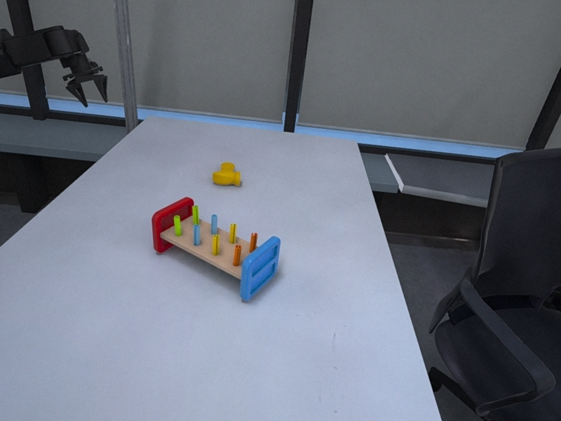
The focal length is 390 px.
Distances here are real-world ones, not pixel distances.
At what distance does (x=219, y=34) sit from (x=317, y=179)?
122.0 cm

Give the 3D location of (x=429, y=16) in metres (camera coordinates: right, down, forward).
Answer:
(0.729, -0.952, 1.930)

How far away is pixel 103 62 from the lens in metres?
2.087

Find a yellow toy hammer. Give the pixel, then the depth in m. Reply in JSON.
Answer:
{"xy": [224, 175], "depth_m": 1.067}

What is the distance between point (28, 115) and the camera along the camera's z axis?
2.229 m

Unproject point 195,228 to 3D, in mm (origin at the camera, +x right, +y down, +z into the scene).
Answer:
(-160, 34, 740)

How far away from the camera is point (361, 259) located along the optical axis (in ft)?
2.827

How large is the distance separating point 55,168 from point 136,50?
79.8 centimetres

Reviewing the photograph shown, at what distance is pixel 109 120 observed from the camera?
2.232 m

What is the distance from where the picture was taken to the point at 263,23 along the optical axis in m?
1.969

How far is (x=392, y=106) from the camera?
216.0 cm

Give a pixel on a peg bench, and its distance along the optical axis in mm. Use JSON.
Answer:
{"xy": [240, 265], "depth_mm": 721}

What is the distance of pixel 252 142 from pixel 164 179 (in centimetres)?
40.3

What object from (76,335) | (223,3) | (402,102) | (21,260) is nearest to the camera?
(76,335)

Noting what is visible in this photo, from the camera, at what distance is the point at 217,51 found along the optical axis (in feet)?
6.701

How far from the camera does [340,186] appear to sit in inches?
45.51

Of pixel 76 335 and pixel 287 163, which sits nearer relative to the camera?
pixel 76 335

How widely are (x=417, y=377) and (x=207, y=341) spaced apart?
13.15 inches

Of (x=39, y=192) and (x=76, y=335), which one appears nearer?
(x=76, y=335)
